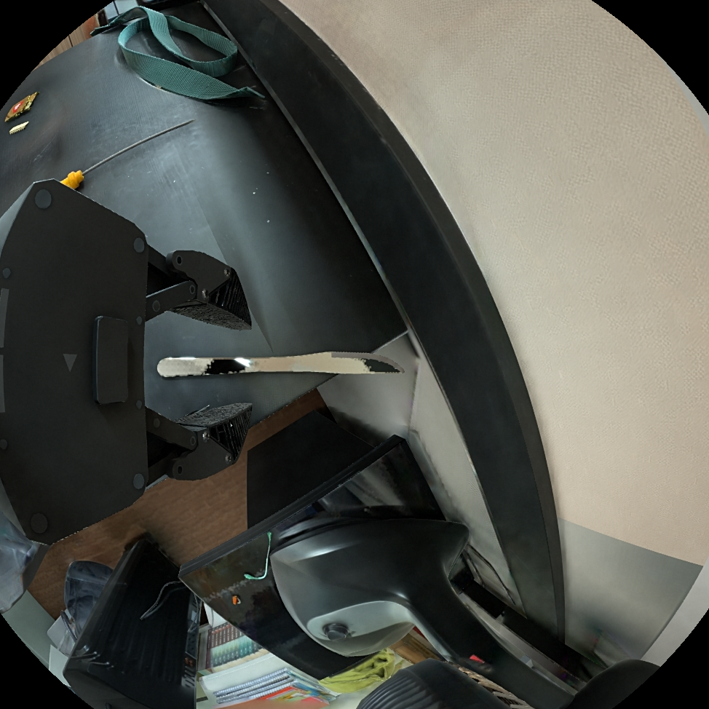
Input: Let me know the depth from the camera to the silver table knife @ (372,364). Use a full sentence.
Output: The silver table knife @ (372,364) has a depth from the camera of 256 millimetres.
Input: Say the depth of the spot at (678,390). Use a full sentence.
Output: The camera depth at the spot at (678,390) is 88 millimetres.
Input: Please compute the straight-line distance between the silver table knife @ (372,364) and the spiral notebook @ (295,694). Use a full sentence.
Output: The distance separating the silver table knife @ (372,364) and the spiral notebook @ (295,694) is roughly 902 millimetres.
